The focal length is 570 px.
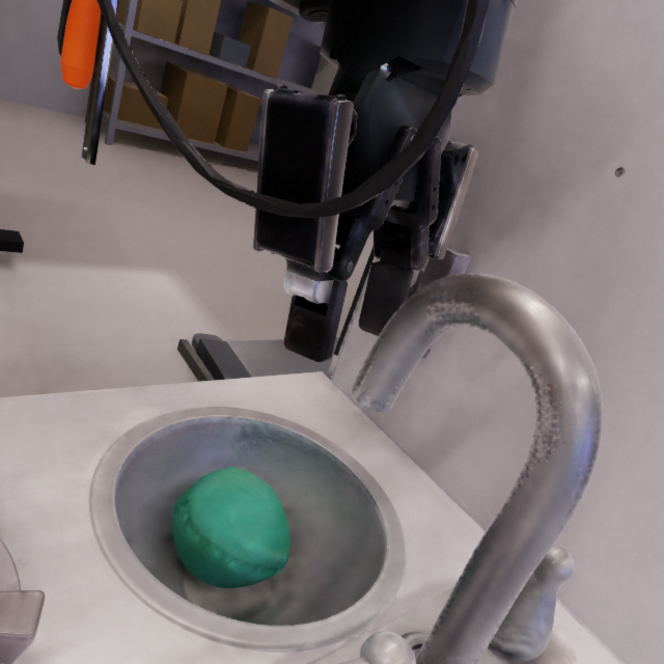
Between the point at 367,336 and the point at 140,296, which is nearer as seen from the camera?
the point at 367,336

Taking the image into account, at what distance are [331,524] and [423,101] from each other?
0.245 meters

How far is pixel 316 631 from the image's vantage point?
0.239 meters

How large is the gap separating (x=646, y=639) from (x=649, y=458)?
0.289 feet

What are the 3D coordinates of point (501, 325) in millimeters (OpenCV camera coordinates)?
(55, -2, 184)

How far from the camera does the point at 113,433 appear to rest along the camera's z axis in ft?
1.010

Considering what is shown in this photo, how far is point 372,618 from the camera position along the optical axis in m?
0.255

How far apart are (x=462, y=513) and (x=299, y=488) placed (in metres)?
0.103

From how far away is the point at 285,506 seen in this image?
1.191 ft

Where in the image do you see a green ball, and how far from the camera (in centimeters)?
(253, 545), 29.0 centimeters

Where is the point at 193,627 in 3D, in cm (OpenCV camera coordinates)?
(-5.4, 11.6, 22.3)

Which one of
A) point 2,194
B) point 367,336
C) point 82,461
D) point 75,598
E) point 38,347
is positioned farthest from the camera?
point 2,194

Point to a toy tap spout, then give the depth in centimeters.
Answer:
[442,305], 20.3 centimeters

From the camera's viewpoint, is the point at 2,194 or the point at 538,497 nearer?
the point at 538,497

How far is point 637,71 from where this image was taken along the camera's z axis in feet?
0.898

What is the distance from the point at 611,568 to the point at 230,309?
1.338 m

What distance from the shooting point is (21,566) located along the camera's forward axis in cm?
22.2

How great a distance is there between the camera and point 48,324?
1.189m

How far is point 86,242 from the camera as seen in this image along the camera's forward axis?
5.360 feet
